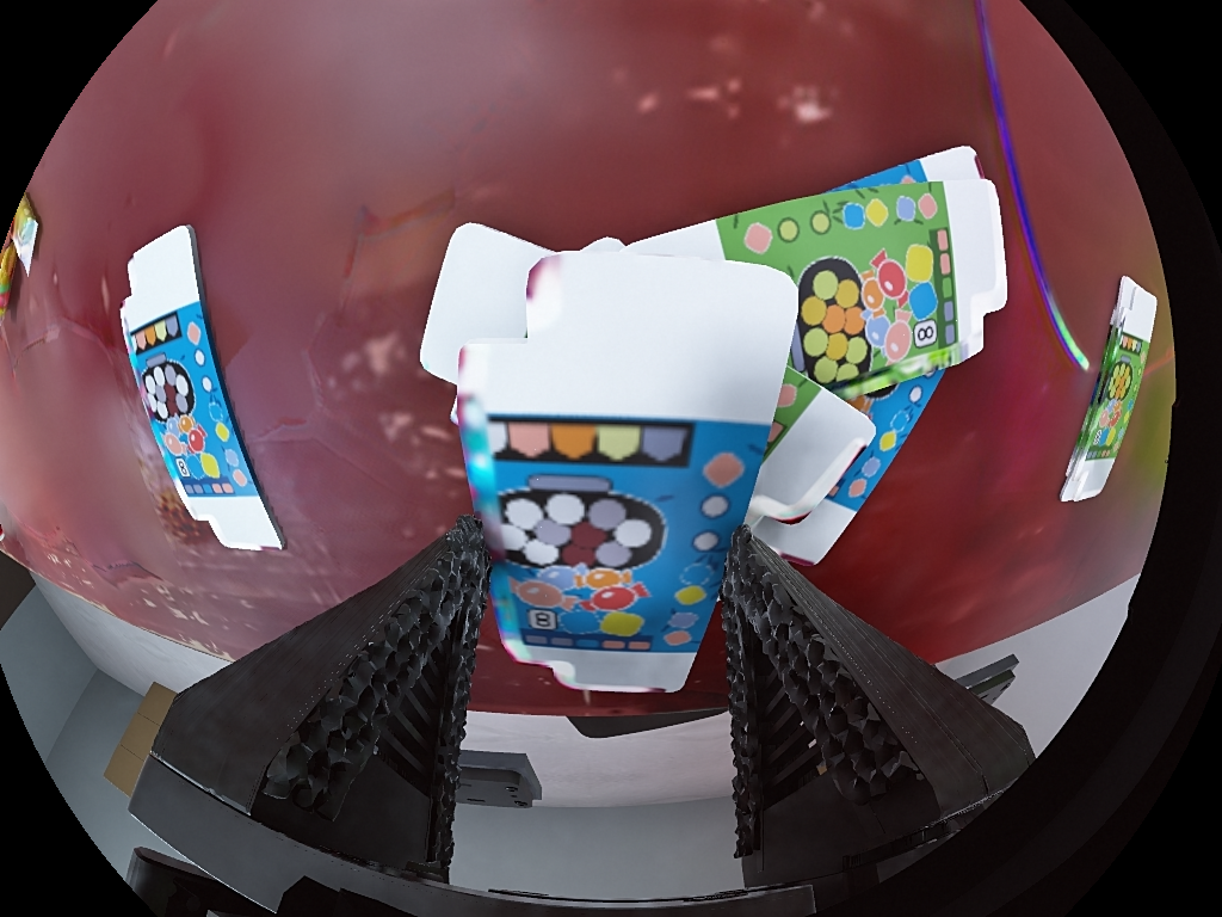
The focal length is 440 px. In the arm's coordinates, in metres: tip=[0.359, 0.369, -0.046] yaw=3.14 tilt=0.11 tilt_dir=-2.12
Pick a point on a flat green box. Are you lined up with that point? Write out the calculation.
Flat green box: at (1100, 441)
Going straight down, the gripper lands at: (602, 468)
Offset right in the picture ≈ 0.281 m
Offset up in the picture ≈ 0.019 m
Picture right, in the arm's axes = (cos(yaw), sin(yaw)) = (cos(3.14), sin(3.14)) = (-1.000, 0.002)
Picture up, in the arm's axes = (-sin(yaw), cos(yaw)) = (-0.002, -1.000)
Move = offset right × picture right + offset up × picture up = 0.281 × (-1.000, 0.002) + 0.019 × (-0.002, -1.000) = (-0.281, -0.018) m
Target = tip + move = (0.359, 0.369) + (-0.281, -0.018) = (0.078, 0.351) m
Distance to move = √((-0.281)² + (-0.018)²) = 0.282 m
Lined up (within 0.02 m)? 0.282 ≥ 0.02, so no
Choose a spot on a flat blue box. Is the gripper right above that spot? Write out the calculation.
Flat blue box: at (190, 426)
Going straight down, the gripper lands at: (602, 468)
Offset right in the picture ≈ -0.166 m
Offset up in the picture ≈ 0.013 m
Picture right, in the arm's axes = (cos(yaw), sin(yaw)) = (cos(3.14), sin(3.14)) = (-1.000, 0.002)
Picture up, in the arm's axes = (-sin(yaw), cos(yaw)) = (-0.002, -1.000)
Move = offset right × picture right + offset up × picture up = -0.166 × (-1.000, 0.002) + 0.013 × (-0.002, -1.000) = (0.166, -0.013) m
Target = tip + move = (0.359, 0.369) + (0.166, -0.013) = (0.525, 0.356) m
Distance to move = √(0.166² + (-0.013)²) = 0.167 m
Lined up (within 0.02 m)? 0.167 ≥ 0.02, so no
